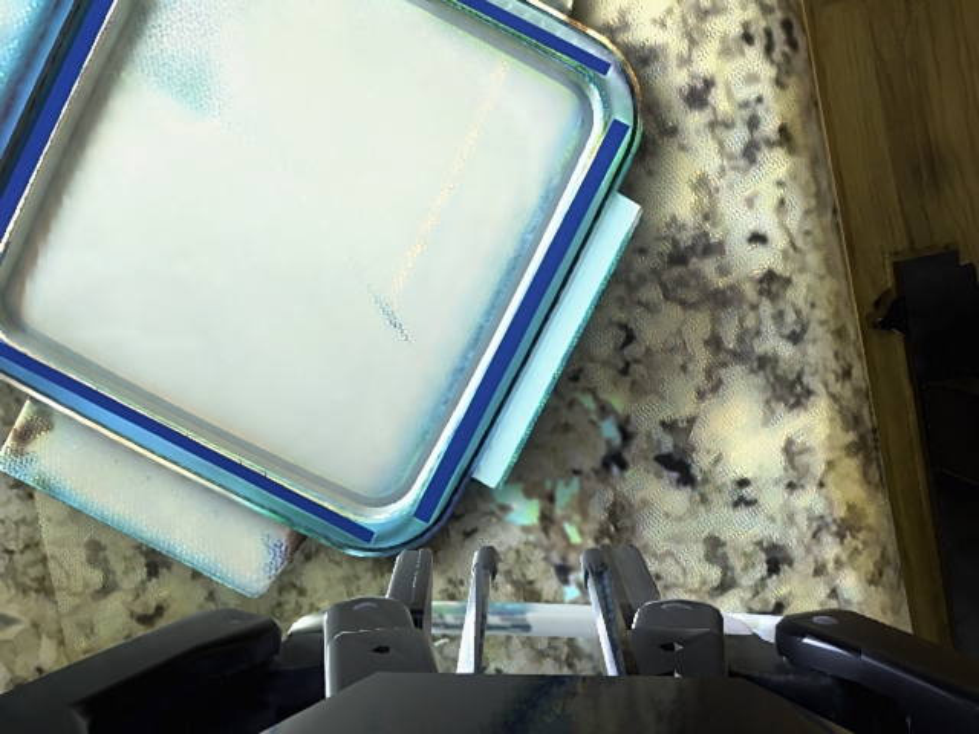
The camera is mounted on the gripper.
Q1. Is the surface at column 230, row 184 positioned less than 40 centimeters from the arm's fingertips?
A. Yes B. No
A1. A

Q2. how far should the hand go to the side and up or down to be in front of the surface at column 571, row 317
A. 2 centimeters to the right, 5 centimeters down B. 2 centimeters to the right, 5 centimeters up
A2. B

Q3. Estimate the sideways and vertical offset of the surface at column 426, row 11 from the gripper's line of sight.
A. 2 centimeters to the right, 14 centimeters down B. 2 centimeters to the right, 14 centimeters up C. 2 centimeters to the left, 14 centimeters down D. 2 centimeters to the left, 14 centimeters up
A3. D

Q4. Robot, how far forward along the gripper's axis is the surface at column 571, row 317 from your fingertips?
A. 4 centimeters B. 8 centimeters C. 2 centimeters D. 13 centimeters
A4. D

Q5. How far is the surface at column 426, row 11 beyond where the jaws currently end, along the gripper axis?
A. 15 centimeters B. 9 centimeters
A5. A

